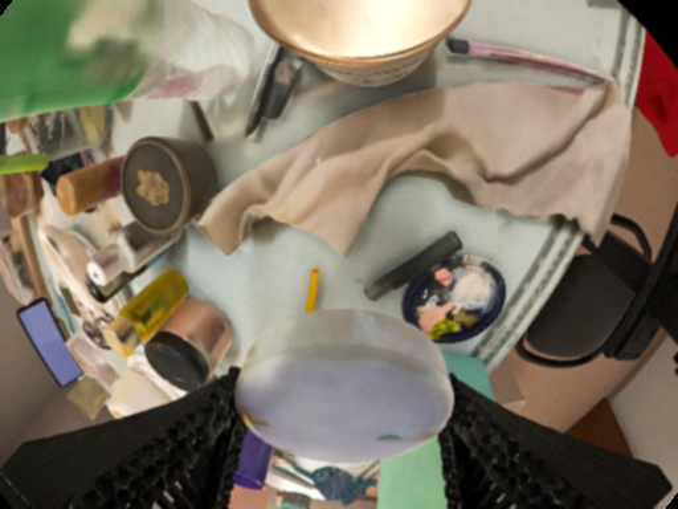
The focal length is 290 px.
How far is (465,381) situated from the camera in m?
0.216

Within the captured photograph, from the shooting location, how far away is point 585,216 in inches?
6.65

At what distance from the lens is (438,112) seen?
148 mm

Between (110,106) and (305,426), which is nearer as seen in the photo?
(305,426)

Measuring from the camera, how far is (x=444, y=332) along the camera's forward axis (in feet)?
0.761

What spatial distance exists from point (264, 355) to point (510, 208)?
187mm

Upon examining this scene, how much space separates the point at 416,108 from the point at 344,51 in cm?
8.5

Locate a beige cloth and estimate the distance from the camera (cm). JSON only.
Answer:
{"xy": [566, 161], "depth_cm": 14.8}

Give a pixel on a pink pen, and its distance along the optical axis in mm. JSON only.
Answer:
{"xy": [497, 53], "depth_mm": 131}

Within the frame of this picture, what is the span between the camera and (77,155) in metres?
0.199

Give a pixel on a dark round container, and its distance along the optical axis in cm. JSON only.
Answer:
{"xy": [170, 167], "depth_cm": 15.9}

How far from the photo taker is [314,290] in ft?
0.752

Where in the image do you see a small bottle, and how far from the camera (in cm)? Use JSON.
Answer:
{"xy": [143, 243], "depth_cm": 18.1}

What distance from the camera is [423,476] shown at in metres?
0.169

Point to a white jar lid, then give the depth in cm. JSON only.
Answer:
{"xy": [346, 358], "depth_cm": 6.1}

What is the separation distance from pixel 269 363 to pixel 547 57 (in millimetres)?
231

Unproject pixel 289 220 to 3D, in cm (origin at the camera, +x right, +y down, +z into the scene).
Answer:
(-3.2, -2.2, 18.2)

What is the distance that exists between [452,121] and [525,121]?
0.173 feet

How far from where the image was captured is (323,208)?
0.609 ft

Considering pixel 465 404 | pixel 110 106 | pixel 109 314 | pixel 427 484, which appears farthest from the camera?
pixel 109 314

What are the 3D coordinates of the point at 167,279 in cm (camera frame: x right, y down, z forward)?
(-16.3, 2.3, 23.7)

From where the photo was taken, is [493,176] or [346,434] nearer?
[346,434]
